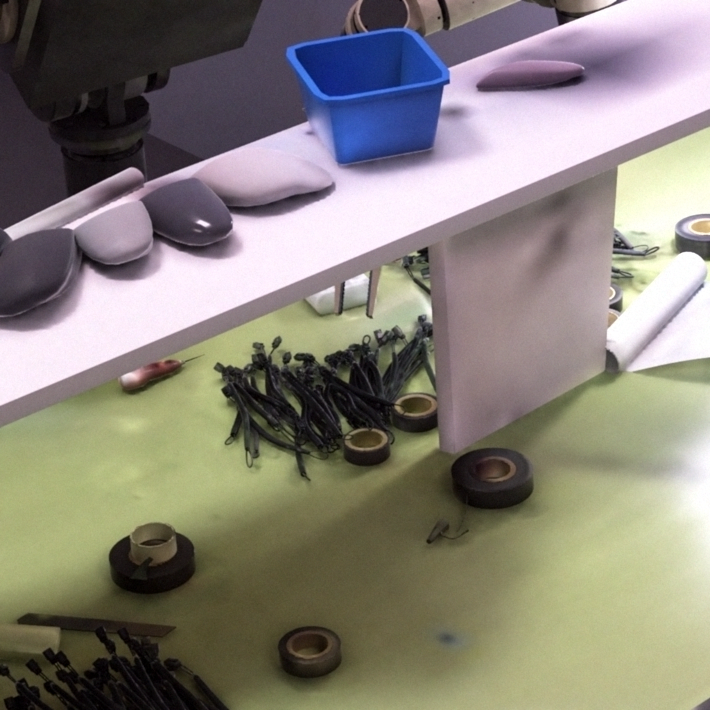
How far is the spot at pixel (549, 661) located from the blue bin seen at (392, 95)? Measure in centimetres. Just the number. 53
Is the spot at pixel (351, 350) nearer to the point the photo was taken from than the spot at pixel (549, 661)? No
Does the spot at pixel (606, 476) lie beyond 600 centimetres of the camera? No
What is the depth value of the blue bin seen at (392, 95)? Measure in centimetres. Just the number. 233
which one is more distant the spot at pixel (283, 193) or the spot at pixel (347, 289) spot at pixel (347, 289)
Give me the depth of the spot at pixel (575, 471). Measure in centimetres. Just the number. 256
